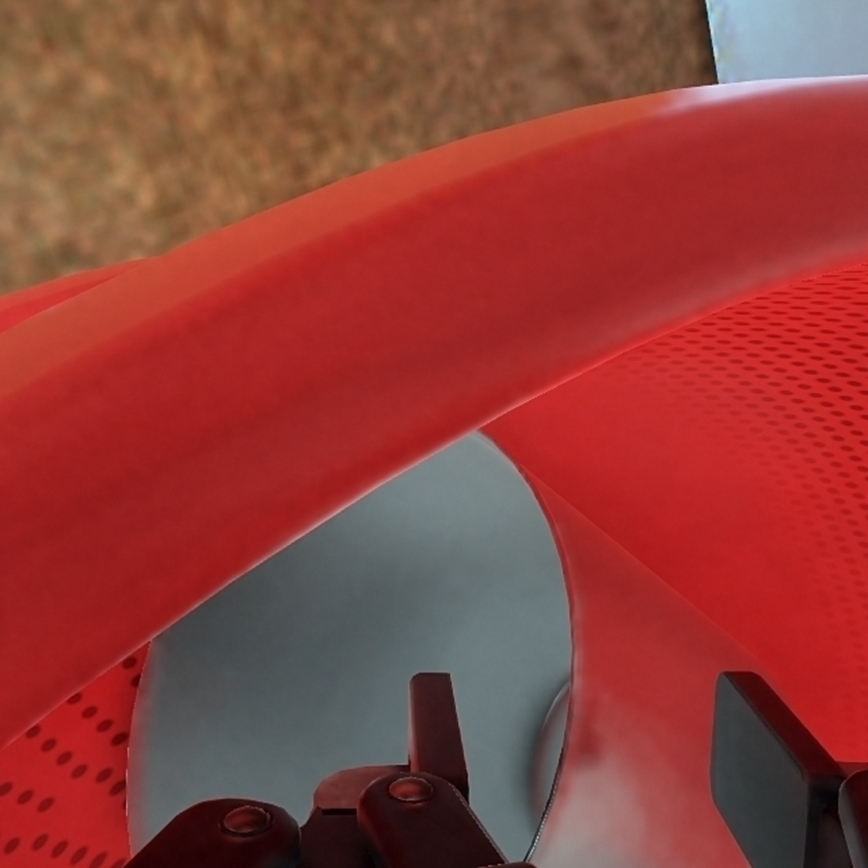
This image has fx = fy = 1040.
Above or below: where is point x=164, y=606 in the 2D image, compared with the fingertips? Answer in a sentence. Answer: In the 2D image, point x=164, y=606 is above the fingertips.
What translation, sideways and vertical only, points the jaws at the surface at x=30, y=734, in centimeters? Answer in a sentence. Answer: Pointing the fingers straight at the surface at x=30, y=734 calls for a shift of 11 cm left and 3 cm down.
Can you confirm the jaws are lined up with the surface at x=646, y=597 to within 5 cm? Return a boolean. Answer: True
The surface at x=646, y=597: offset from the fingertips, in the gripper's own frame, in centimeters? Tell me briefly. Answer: Go 2 cm right, 1 cm up and 3 cm forward.
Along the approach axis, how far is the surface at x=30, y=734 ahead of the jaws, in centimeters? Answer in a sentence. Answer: Depth-wise, along the approach, the surface at x=30, y=734 lies in front of the fingers by 5 cm.
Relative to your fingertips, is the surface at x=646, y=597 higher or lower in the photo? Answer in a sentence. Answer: In the photo, the surface at x=646, y=597 appears higher than the fingertips.
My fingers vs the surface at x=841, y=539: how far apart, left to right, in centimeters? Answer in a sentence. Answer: The TCP must translate sideways to align with the surface at x=841, y=539, by 8 cm right.
